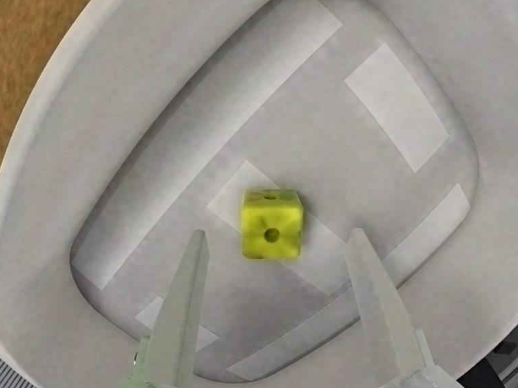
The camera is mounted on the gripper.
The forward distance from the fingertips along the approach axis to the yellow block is 2.5 cm.
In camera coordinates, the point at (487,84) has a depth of 12.0 cm.
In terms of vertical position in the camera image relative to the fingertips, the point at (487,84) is further up.
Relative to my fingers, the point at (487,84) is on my right.
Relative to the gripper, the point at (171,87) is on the left.
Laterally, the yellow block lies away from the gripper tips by 0.4 cm left.
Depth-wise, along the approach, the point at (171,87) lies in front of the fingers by 6.9 cm.
